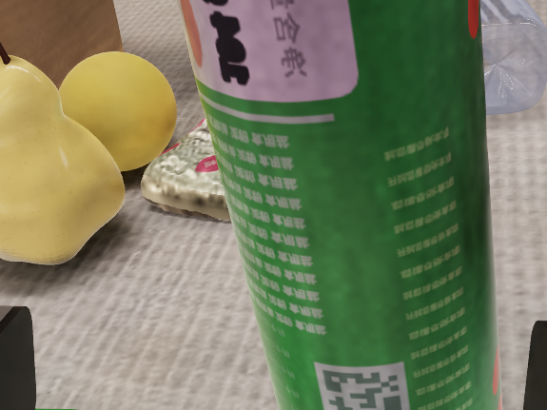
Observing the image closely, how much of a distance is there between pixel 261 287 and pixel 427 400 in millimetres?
50

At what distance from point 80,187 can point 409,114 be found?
9.35 inches

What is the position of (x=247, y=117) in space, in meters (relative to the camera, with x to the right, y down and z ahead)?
(-0.005, -0.018, 0.174)

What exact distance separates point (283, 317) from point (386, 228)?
0.039 m

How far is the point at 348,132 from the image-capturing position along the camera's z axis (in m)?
0.168

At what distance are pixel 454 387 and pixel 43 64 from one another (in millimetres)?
393

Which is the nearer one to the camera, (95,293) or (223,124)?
(223,124)

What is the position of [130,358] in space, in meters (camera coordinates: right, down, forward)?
(-0.057, 0.061, 0.338)

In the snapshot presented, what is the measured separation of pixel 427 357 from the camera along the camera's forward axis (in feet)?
0.659

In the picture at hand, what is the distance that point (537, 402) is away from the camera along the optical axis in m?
0.139

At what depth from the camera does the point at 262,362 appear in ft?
1.050

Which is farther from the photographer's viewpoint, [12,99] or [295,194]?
[12,99]

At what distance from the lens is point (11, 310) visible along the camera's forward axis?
0.139 m

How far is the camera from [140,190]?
0.458 metres

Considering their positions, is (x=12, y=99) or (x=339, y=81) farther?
(x=12, y=99)

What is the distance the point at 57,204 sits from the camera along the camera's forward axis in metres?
0.373

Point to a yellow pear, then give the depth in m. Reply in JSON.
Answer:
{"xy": [4, 177], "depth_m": 0.371}

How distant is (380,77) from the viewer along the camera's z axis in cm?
16.3
